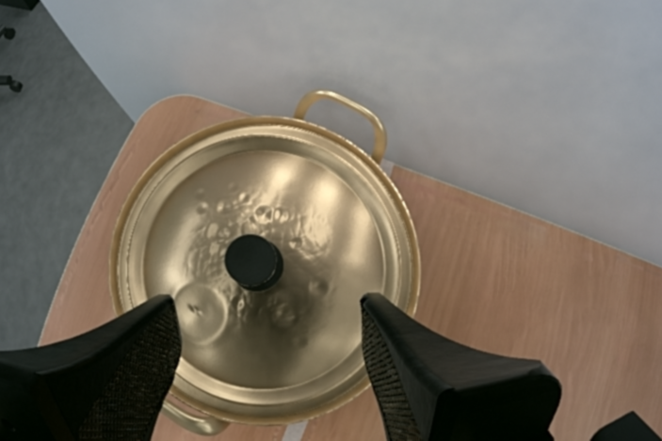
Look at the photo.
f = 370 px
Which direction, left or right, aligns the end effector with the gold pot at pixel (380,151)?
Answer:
right
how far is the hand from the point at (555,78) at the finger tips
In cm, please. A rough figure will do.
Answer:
16 cm
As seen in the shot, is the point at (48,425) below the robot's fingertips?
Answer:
yes
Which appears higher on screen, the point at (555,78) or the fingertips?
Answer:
the point at (555,78)
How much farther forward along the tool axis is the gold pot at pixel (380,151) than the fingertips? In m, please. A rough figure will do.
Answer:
0.09 m
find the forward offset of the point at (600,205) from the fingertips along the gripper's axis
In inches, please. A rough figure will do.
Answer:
4 in
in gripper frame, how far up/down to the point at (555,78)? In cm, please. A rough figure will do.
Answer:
8 cm up
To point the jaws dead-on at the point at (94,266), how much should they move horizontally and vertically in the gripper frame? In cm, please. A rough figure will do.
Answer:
15 cm left, 5 cm down
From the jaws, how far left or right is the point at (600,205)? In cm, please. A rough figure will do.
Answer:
23 cm right
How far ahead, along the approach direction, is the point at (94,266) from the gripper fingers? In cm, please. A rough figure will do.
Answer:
13 cm
